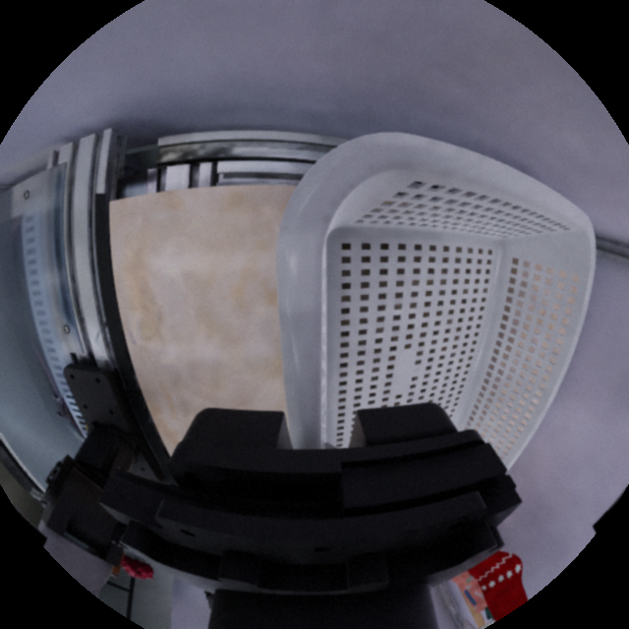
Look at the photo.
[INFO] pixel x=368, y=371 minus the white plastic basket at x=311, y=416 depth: 0.129 m.
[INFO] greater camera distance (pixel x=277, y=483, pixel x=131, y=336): Pixel x=131, y=336.
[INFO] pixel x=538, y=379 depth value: 0.176 m.
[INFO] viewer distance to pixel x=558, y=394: 0.333 m.
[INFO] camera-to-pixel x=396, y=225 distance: 0.166 m.
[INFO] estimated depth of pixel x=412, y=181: 0.082 m.
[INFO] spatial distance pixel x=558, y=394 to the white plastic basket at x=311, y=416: 0.611 m.
